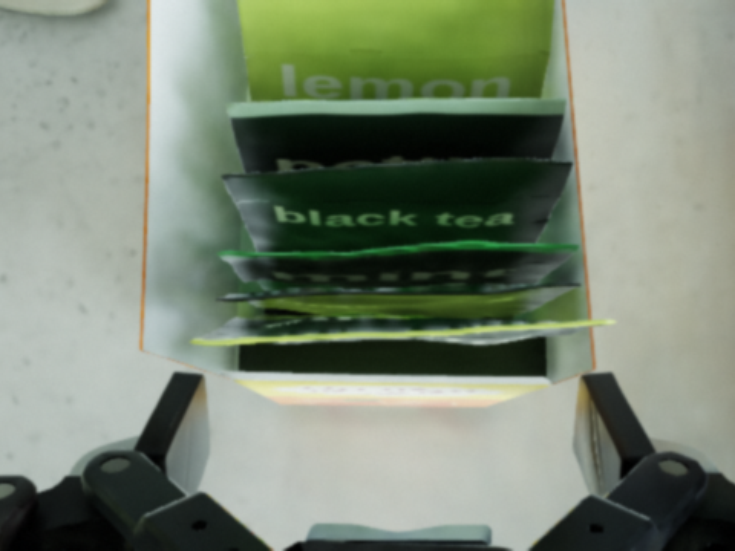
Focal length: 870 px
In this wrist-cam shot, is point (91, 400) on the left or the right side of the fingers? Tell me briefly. The answer is left.
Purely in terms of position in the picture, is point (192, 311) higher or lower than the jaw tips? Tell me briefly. In the picture, point (192, 311) appears higher than the jaw tips.
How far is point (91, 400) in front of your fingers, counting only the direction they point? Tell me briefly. 5.8 cm in the pointing direction.
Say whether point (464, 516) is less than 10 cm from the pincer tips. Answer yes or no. yes
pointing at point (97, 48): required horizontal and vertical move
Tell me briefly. Move 10.2 cm to the left and 6.8 cm up.
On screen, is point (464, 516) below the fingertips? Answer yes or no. Yes.
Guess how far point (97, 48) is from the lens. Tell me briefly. Point (97, 48) sits about 30.5 cm away.
